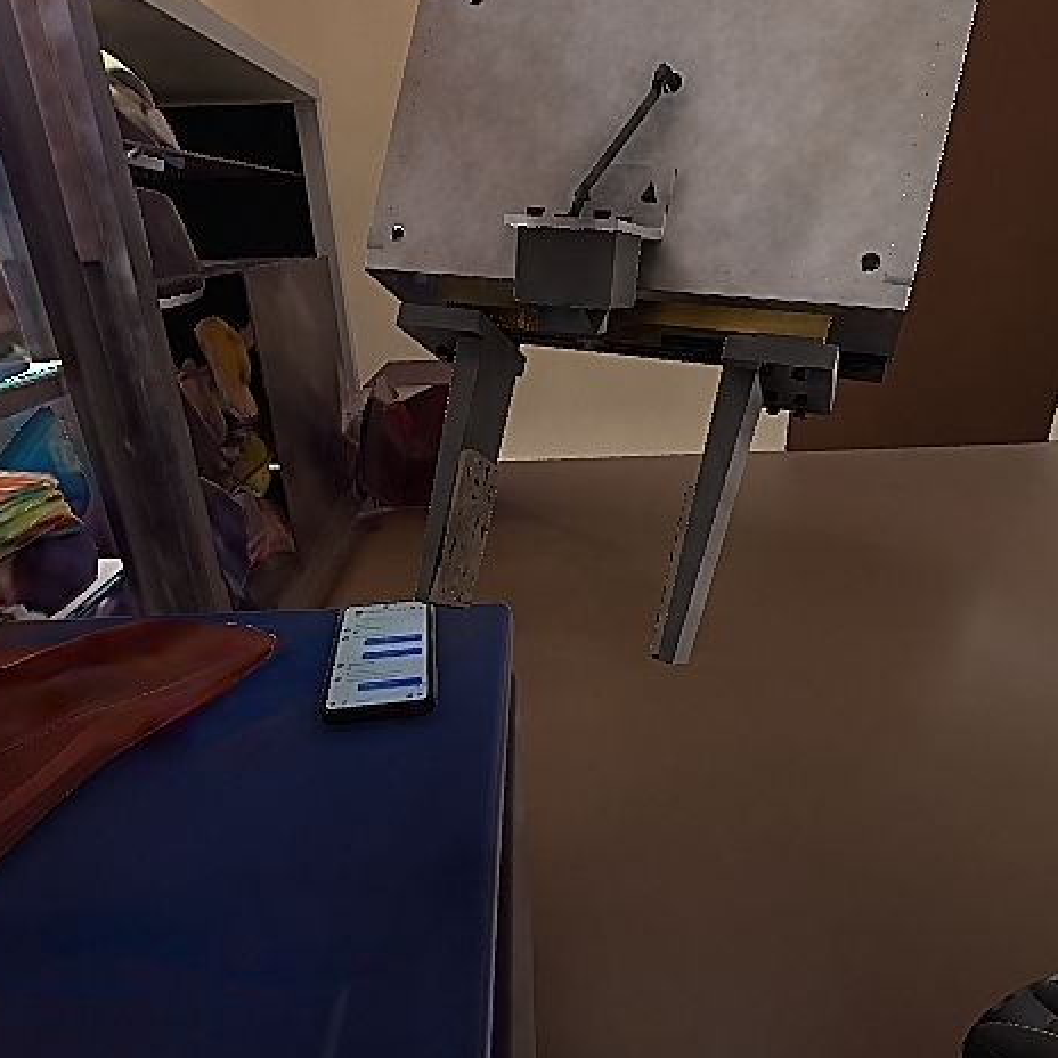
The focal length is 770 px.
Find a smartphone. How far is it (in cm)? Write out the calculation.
Pixel: (370, 644)
Edges: (328, 661), (435, 661)
Size in the image = 435 − 328 = 107 px
True size ≈ 8.2 cm
Depth = focal length × true size ÷ size in the image = 770 × 8.2 ÷ 107 = 59.0 cm
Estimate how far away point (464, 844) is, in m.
0.42
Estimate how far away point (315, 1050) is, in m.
0.32
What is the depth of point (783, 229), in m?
0.18
